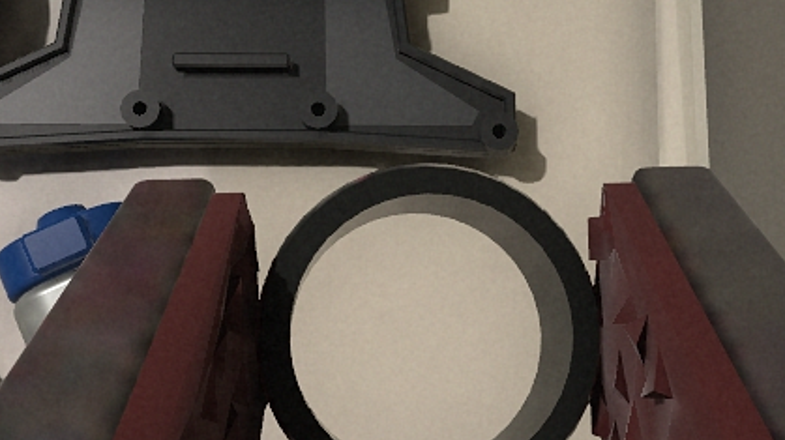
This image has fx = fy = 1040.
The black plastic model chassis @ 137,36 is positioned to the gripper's left.
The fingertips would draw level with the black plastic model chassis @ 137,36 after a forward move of 81mm.
